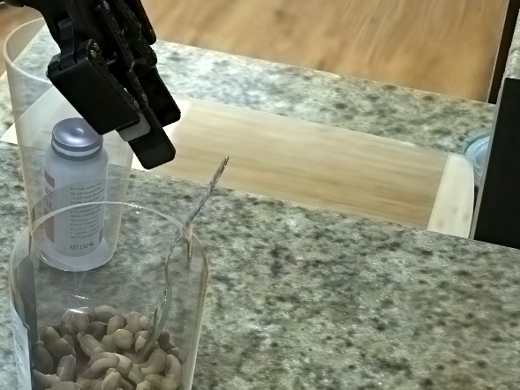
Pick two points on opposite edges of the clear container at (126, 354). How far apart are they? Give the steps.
Actual span ≈ 12.2 cm
Edge pixels: (12, 322), (201, 322)
Span in pixels = 201 - 12 = 189 px
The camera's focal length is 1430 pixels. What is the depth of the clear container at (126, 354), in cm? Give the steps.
Distance = focal length * actual span / span in pixels = 1430 * 12.2 / 189 = 92.3 cm
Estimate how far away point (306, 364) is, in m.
1.07
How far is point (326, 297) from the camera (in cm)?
113.7
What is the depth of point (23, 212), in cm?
121.0
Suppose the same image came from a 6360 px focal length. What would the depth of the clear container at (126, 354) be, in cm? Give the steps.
Distance = focal length * actual span / span in pixels = 6360 * 12.2 / 189 = 410.5 cm
